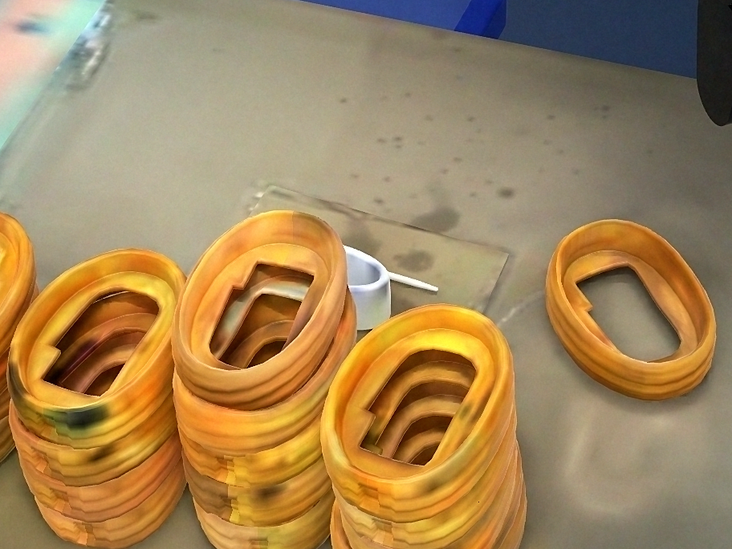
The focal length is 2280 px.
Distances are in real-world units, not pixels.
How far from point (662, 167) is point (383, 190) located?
0.13 metres

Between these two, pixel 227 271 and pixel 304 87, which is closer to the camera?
pixel 227 271

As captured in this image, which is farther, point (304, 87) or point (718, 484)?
point (304, 87)

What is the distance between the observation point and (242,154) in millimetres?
1056

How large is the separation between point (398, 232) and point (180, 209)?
0.10m

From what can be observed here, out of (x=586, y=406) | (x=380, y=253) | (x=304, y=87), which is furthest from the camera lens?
(x=304, y=87)

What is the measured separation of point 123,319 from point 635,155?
0.27 m

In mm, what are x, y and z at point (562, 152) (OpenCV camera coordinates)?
(90, -56, 1049)

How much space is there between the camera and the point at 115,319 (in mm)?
907

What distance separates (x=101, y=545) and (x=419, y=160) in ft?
0.85

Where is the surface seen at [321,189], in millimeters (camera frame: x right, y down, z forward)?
(-20, -39, 1037)

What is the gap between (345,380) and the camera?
32.27 inches

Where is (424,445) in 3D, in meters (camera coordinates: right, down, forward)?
(0.023, 0.066, 0.880)

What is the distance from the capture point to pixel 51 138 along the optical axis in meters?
1.07

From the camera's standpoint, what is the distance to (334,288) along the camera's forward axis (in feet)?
2.78

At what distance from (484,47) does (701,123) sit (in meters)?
0.12

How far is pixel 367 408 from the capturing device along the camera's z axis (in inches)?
32.22

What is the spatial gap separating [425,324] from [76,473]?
0.14 meters

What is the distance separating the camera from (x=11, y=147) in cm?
106.5

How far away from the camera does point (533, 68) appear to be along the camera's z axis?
1.09 meters

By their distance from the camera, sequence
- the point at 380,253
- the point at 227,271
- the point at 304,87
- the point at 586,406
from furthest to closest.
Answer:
the point at 304,87 → the point at 380,253 → the point at 586,406 → the point at 227,271

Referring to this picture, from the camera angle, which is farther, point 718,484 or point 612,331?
point 612,331

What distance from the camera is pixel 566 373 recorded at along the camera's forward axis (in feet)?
3.11
